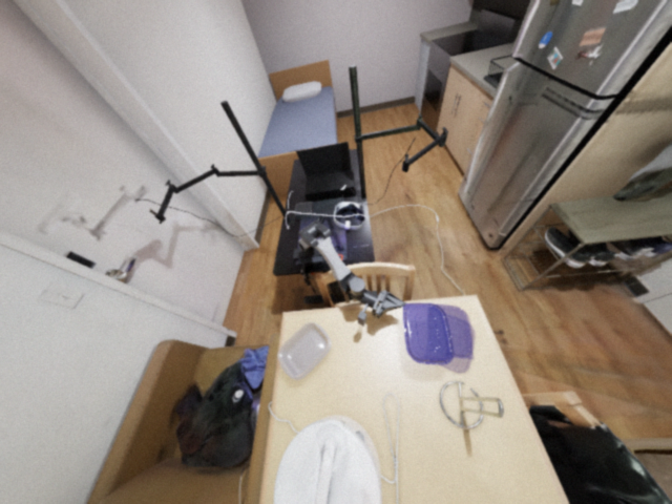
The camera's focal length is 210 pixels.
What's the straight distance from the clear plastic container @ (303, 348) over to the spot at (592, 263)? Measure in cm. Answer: 175.7
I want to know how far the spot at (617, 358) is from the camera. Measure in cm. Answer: 129.9
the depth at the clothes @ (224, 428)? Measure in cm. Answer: 93.2
